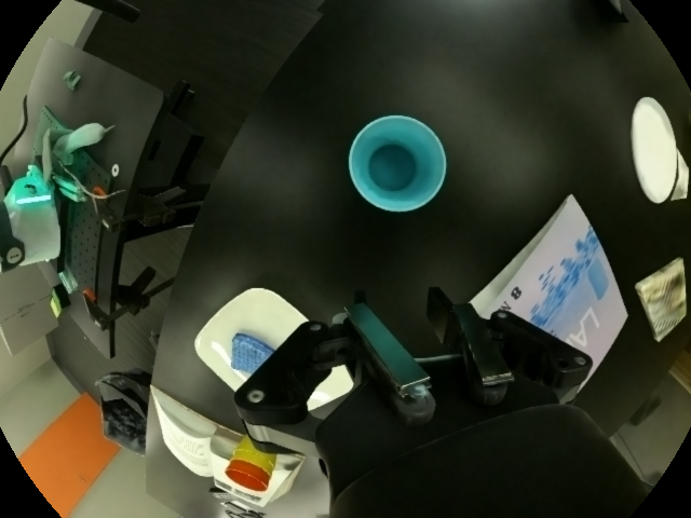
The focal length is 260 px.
move needed by the fingertips to reach the yellow cup at [258, 461], gripper frame
Give it in centimetres. A rough figure will do.
Answer: 17 centimeters left, 33 centimeters down, 7 centimeters forward
move needed by the fingertips to reach the light blue cup at [408, 150], gripper frame
Give it in centimetres. A rough figure will do.
Answer: 3 centimeters right, 11 centimeters up, 12 centimeters forward
move needed by the fingertips to reach the spot at [362, 69], gripper frame
Give it in centimetres. A rough figure will do.
Answer: 2 centimeters left, 21 centimeters up, 14 centimeters forward
